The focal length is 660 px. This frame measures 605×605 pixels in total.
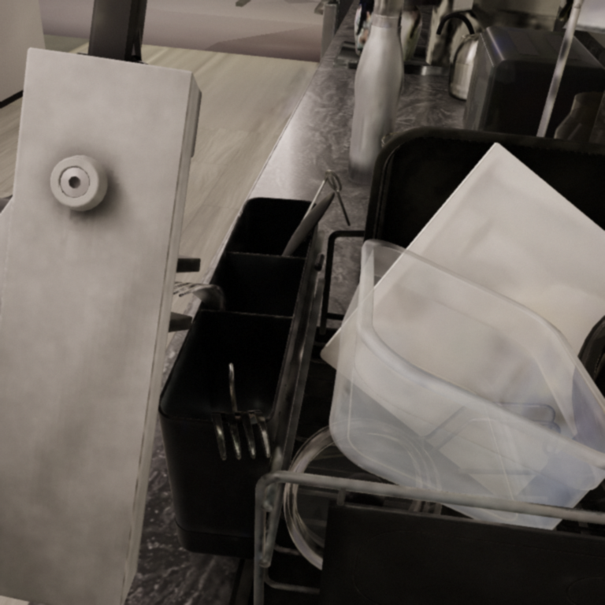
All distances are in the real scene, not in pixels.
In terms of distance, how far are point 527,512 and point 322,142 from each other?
0.91 m

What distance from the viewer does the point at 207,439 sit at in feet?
1.08

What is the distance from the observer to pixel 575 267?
43.0 centimetres

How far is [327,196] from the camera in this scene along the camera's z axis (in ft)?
1.57

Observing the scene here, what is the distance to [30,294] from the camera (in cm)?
15.5

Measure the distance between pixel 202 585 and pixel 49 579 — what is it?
28.2 cm

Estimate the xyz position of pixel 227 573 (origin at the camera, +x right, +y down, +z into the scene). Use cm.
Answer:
(-4.9, 17.6, 42.9)

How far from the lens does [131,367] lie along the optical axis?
156mm

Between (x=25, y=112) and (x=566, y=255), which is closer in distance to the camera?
(x=25, y=112)

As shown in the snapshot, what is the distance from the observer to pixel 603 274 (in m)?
0.43

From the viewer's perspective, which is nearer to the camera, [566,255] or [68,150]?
[68,150]

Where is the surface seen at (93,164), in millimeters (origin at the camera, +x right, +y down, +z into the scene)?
(-46, -30, 145)

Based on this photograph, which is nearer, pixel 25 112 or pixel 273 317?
pixel 25 112

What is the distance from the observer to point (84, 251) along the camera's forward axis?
6.03 inches

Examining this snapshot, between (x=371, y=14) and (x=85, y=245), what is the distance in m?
1.45

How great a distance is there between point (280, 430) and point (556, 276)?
0.22 metres

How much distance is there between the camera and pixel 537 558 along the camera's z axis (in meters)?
0.30
